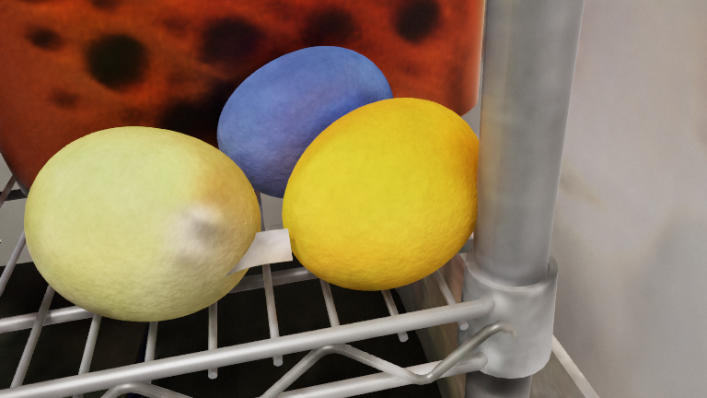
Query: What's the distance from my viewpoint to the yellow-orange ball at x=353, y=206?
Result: about 17.5 centimetres
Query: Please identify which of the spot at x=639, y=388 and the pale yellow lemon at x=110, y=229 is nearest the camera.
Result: the pale yellow lemon at x=110, y=229
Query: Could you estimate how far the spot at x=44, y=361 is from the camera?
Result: about 62.7 centimetres
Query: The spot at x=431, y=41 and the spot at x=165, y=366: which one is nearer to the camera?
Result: the spot at x=165, y=366
